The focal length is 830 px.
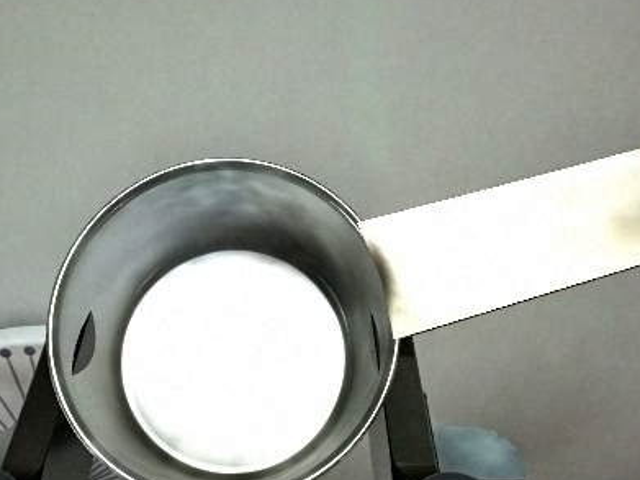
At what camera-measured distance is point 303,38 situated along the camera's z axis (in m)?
0.17

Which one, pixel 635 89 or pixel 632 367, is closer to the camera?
pixel 635 89

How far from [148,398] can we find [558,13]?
0.12m

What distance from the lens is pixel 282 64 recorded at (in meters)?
0.18

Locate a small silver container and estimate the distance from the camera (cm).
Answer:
(218, 302), 15.9 cm

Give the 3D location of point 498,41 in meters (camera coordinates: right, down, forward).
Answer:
(0.038, -0.043, 0.177)

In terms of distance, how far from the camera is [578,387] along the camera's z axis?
22.7cm

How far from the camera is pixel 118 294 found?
0.15 m

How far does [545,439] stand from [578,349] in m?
0.03

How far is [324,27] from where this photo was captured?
17.3 centimetres

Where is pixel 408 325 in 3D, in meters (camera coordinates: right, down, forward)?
(0.013, 0.013, 0.128)

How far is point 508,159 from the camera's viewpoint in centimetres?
19.2

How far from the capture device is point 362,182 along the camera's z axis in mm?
193

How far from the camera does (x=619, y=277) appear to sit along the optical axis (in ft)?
0.69

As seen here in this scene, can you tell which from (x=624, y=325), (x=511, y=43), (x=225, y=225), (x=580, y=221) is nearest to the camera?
(x=580, y=221)

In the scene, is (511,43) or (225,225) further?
(511,43)

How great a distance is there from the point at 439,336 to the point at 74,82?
11.0 centimetres

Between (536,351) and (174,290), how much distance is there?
10.6 centimetres
